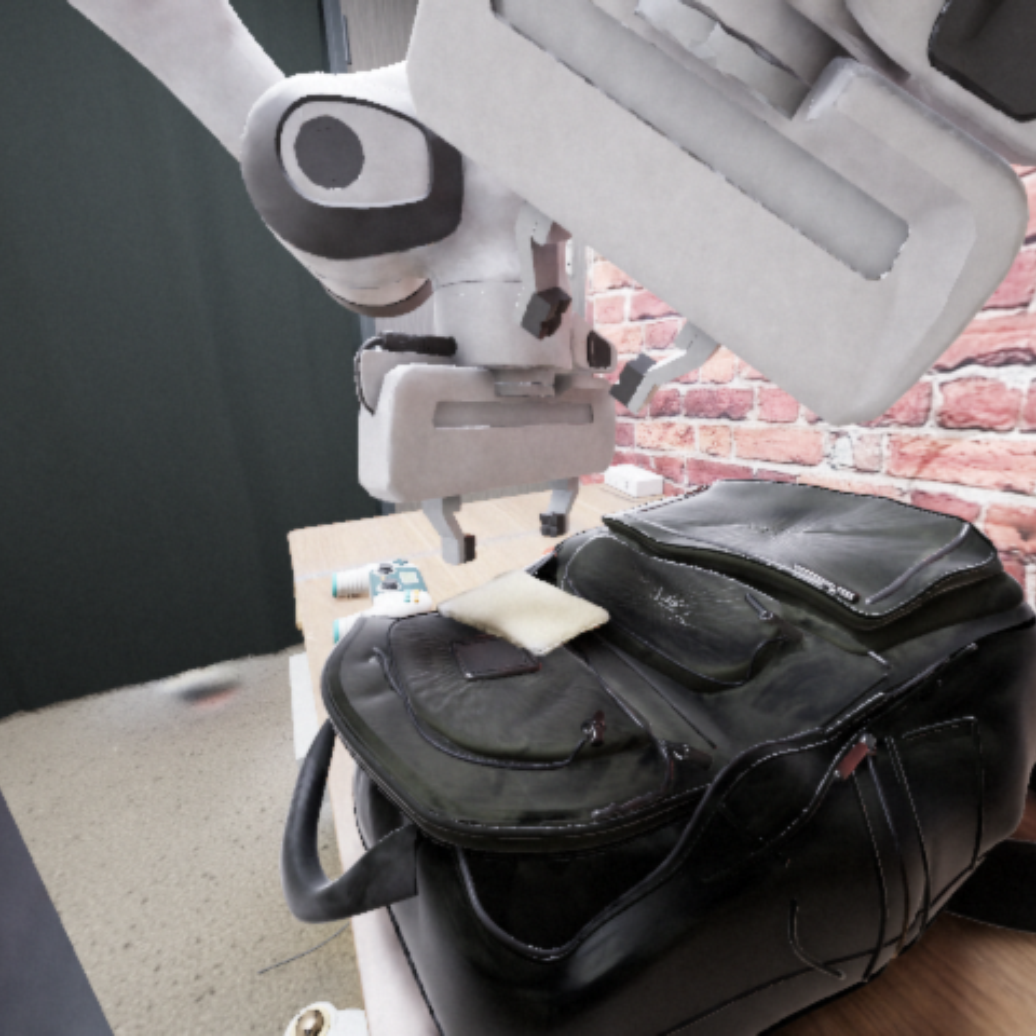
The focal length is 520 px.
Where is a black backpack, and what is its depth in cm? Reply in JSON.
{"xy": [534, 851], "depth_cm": 20.7}
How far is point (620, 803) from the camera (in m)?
0.223
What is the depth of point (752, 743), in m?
0.278
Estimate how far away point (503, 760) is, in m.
0.238
